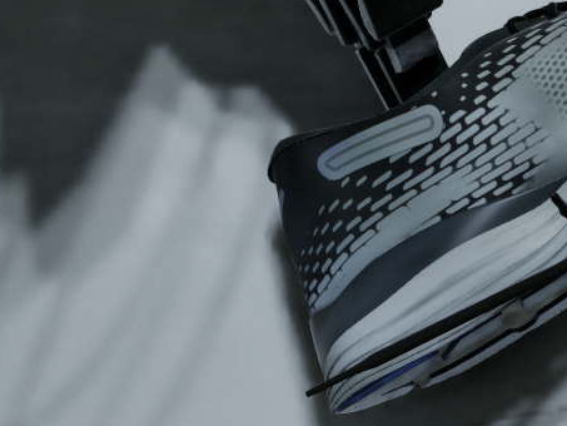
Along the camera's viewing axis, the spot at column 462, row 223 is 33.0 cm out.
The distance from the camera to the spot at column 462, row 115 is 34.3 cm.
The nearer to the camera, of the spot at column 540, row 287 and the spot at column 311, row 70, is the spot at column 540, row 287.
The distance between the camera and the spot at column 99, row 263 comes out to 44.0 cm.
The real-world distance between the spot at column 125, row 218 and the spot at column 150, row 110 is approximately 5.2 cm.
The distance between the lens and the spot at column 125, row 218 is 44.5 cm.
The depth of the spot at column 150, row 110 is 46.0 cm.
